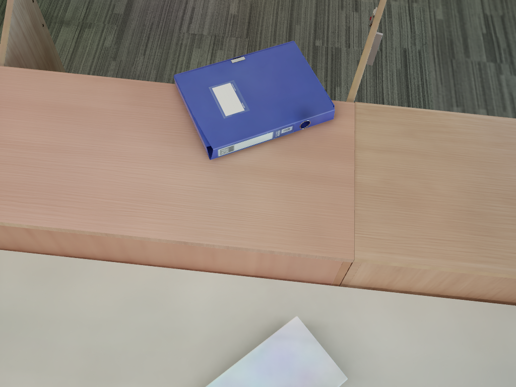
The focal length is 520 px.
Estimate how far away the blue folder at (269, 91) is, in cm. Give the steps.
Actual span: about 32.2 cm
Edges: (190, 118), (316, 76)
Span in the image = sqrt((316 - 190)^2 + (118 - 76)^2) = 133 px
Depth = focal length * actual span / span in the image = 520 * 32.2 / 133 = 125.9 cm
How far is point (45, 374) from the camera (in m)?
1.06
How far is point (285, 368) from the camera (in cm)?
100.3
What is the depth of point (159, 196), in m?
1.11
